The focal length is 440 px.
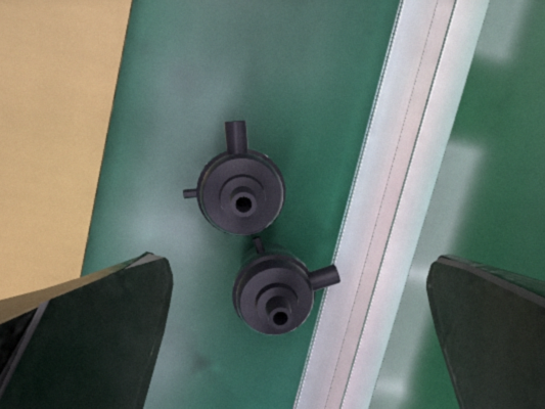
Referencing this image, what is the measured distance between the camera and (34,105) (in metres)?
0.186

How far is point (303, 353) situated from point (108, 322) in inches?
6.47

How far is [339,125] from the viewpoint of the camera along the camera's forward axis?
204 millimetres

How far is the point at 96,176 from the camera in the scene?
0.194m

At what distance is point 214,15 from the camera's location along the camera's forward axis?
0.618 feet

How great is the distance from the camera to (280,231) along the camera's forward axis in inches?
8.33

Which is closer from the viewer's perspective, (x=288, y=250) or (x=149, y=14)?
(x=149, y=14)

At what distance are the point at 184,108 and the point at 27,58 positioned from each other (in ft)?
0.211

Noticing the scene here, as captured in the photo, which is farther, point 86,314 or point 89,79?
point 89,79

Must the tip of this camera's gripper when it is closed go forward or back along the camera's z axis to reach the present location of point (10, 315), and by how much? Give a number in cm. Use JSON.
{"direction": "back", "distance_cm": 5.0}

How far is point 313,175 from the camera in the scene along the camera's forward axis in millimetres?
207

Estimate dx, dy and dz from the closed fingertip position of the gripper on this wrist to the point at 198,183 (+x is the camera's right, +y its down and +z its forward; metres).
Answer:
(-0.035, -0.020, 0.064)

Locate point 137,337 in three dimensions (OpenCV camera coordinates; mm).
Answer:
(-28, 28, 93)

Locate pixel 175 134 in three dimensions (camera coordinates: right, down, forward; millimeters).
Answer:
(-43, -31, 197)

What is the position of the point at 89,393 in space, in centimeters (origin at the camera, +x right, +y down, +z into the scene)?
(-3.0, 3.1, 7.2)

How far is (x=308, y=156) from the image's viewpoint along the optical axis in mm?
205

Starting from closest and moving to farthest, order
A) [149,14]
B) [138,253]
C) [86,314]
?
[86,314] → [149,14] → [138,253]

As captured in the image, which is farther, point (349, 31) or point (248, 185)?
point (349, 31)

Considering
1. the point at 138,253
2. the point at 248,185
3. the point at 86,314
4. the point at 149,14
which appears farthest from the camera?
the point at 138,253

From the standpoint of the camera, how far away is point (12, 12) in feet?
0.584

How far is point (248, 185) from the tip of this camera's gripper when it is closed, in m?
0.059

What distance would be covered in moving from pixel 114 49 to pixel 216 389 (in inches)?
6.60

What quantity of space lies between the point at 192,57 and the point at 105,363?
0.476ft

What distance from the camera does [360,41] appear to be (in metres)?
0.196

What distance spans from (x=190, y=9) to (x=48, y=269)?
130mm

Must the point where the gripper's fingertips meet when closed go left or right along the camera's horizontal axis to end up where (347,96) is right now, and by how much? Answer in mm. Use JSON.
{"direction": "right", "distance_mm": 28}

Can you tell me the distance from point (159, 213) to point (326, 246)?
3.20 inches
